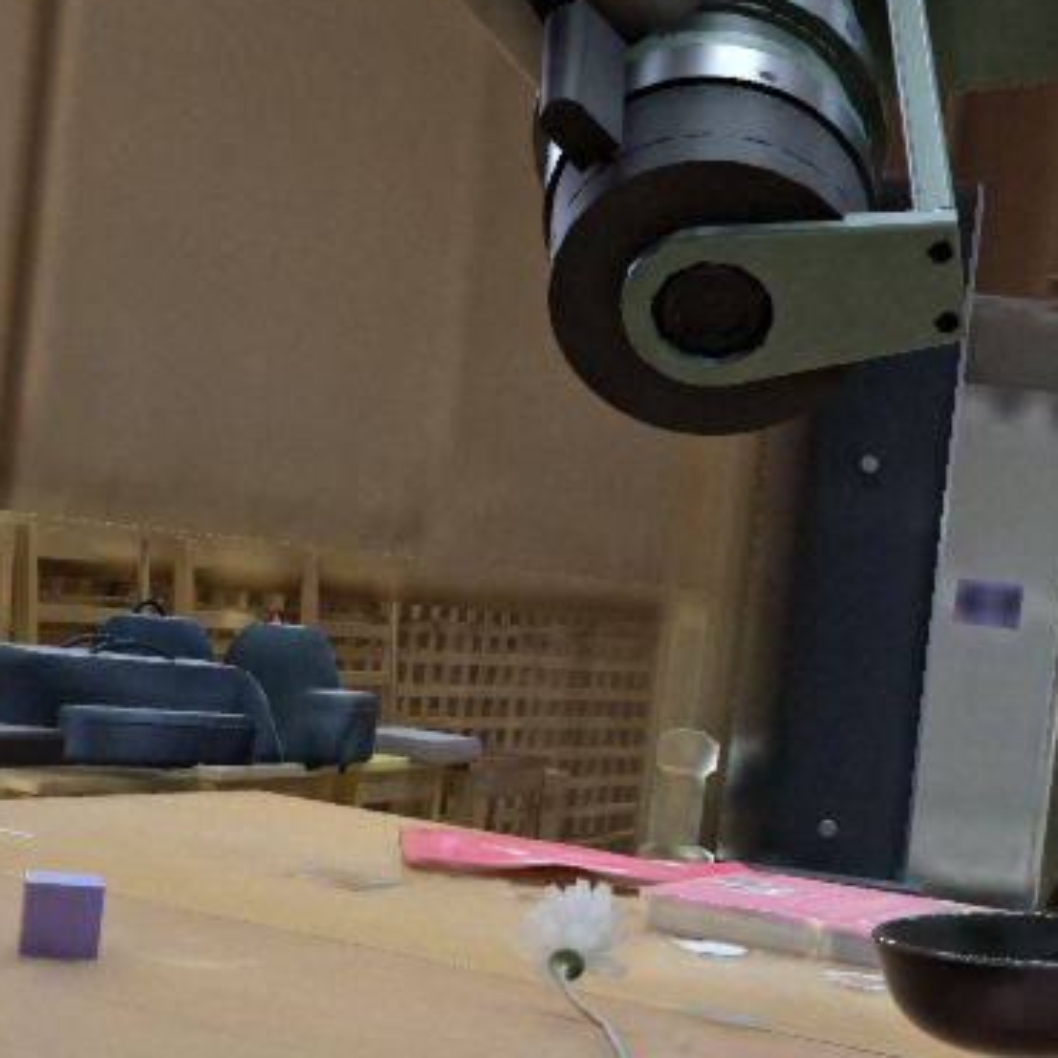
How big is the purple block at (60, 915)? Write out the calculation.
True size ≈ 3.2 cm
Endpoints: (58, 957), (64, 874)
Size in pixels = √((64 − 58)² + (957 − 874)²) = 83 px
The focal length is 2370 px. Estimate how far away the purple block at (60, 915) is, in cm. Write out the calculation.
Distance from the camera = focal length × true size / size in pixels = 2370 × 3.2 / 83 = 91.4 cm
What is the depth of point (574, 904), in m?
0.942
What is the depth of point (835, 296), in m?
0.469
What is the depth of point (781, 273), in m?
0.464
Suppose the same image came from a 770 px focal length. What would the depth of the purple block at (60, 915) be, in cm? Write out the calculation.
Distance from the camera = focal length × true size / size in pixels = 770 × 3.2 / 83 = 29.7 cm
